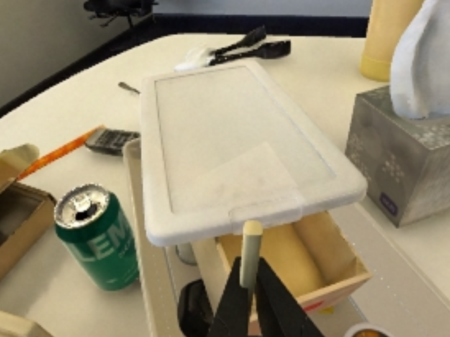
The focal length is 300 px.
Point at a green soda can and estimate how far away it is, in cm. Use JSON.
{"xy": [81, 230], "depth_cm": 28.1}
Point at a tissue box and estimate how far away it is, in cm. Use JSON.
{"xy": [417, 163], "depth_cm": 30.5}
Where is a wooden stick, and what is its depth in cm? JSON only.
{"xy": [248, 234], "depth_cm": 9.3}
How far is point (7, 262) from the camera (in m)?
0.378
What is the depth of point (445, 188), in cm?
33.7
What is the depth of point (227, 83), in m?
0.468
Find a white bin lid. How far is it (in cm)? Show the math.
Position in the image: (229, 148)
Edge pixels: (141, 164), (324, 133)
Size in pixels = √((324 − 141)² + (164 − 133)²) = 186 px
Real size ≈ 20.3 cm
Distance from the camera = focal length × real size ÷ size in pixels = 300 × 20.3 ÷ 186 = 32.7 cm
